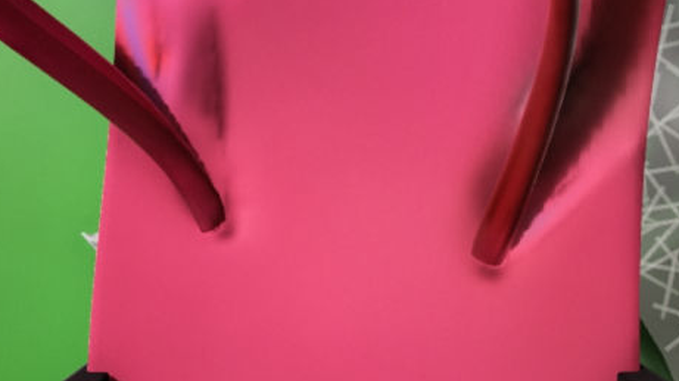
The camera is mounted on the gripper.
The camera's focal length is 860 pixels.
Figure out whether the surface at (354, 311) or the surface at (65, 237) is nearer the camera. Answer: the surface at (354, 311)
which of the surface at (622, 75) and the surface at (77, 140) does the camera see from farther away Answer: the surface at (77, 140)
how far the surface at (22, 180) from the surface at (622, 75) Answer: 0.136 m
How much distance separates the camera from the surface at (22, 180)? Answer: 0.186 m
